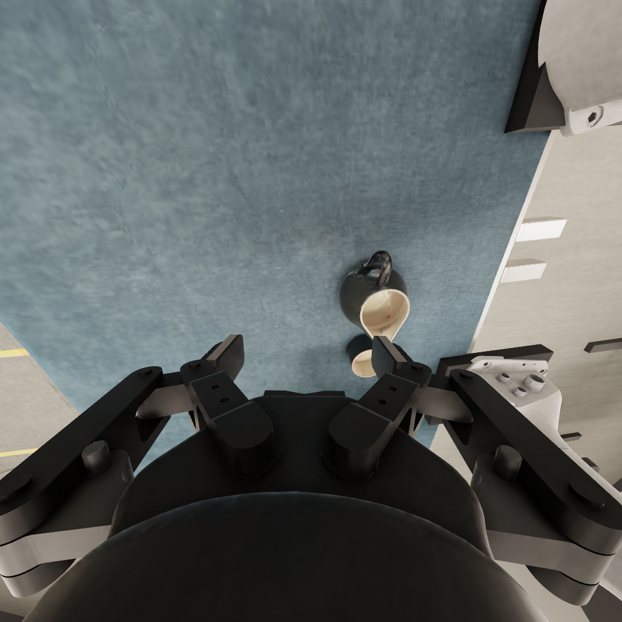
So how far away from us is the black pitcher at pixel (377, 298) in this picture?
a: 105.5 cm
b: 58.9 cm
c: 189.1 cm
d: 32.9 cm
d
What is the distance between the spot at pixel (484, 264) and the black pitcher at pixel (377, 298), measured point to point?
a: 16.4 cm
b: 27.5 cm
a
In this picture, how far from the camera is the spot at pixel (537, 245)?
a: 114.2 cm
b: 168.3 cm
a
